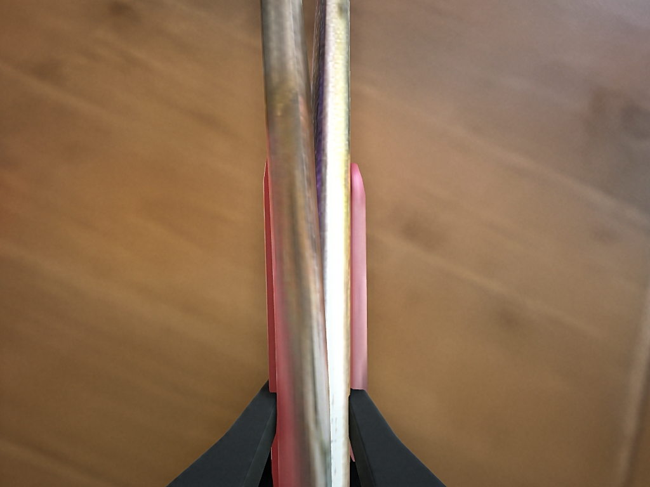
Length of the straight line joining the spot at (277, 328) and the spot at (264, 447)? In centimeters, please. Reply in plain English.
Answer:
Roughly 2.5 centimetres.
Length of the straight line joining the spot at (359, 439) and the spot at (324, 131)? In centimeters, please. Reply in plain English.
Answer:
Roughly 7.8 centimetres.
Length of the straight line joining the spot at (292, 42) and the spot at (315, 472)? In centimeters, please. Reply in plain English.
Answer:
Roughly 11.1 centimetres.
please estimate depth for the spot at (359, 439)
In centimeters, please. Reply in plain English.
Answer:
About 6.8 centimetres from the camera.
From this vantage point, how far off is the spot at (324, 131)? In centimeters, please. Reply in plain English.
Answer:
About 9.8 centimetres.
From this vantage point, how far off is the spot at (292, 42)? In centimeters, please. Reply in plain English.
Answer:
I'd estimate 9.5 centimetres.
